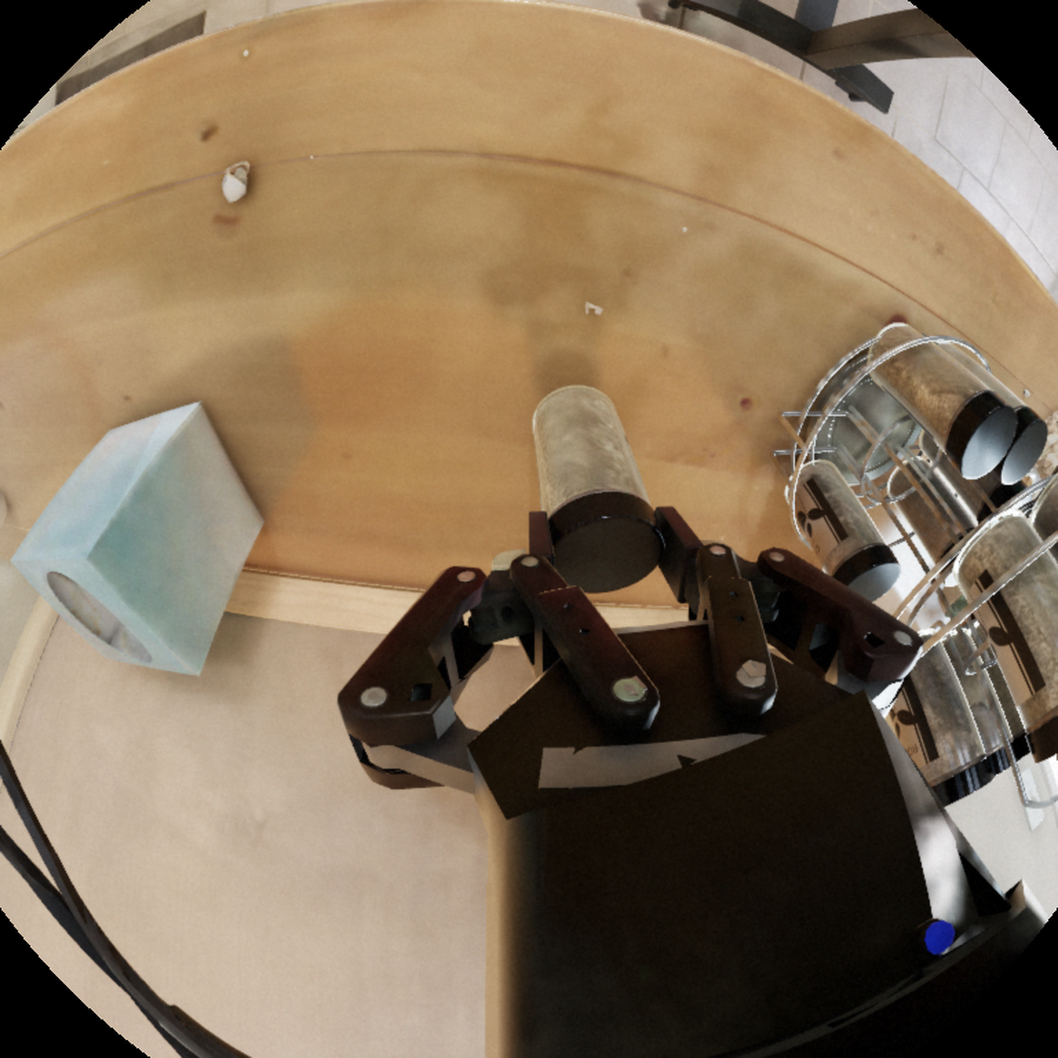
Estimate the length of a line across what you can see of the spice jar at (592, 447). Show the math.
Physical size ≈ 4.0 cm
Edge pixels: (536, 455), (629, 443)
Size in pixels = √((629 - 536)² + (455 - 443)²) = 94 px
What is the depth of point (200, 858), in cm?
18.4
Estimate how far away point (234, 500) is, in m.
0.266
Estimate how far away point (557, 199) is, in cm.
16.4
